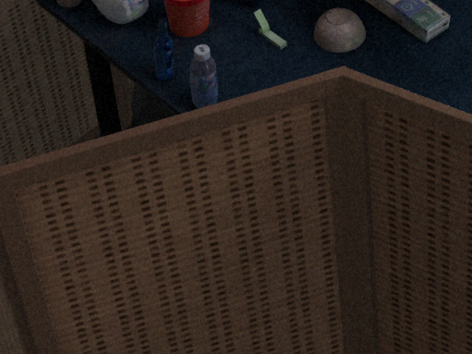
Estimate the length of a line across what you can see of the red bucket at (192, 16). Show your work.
Actual size ≈ 9.1 cm
Edges: (168, 20), (208, 15)
Size in the image = √((208 - 168)² + (20 - 15)²) = 40 px
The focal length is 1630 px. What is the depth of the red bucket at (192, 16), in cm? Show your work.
Depth = focal length · actual size / size in the image = 1630 · 9.1 / 40 = 370.8 cm
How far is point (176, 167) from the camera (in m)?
2.197
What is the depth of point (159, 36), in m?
3.470
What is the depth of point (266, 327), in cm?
250.2
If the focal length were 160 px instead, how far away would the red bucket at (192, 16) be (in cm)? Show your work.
Depth = focal length · actual size / size in the image = 160 · 9.1 / 40 = 36.4 cm
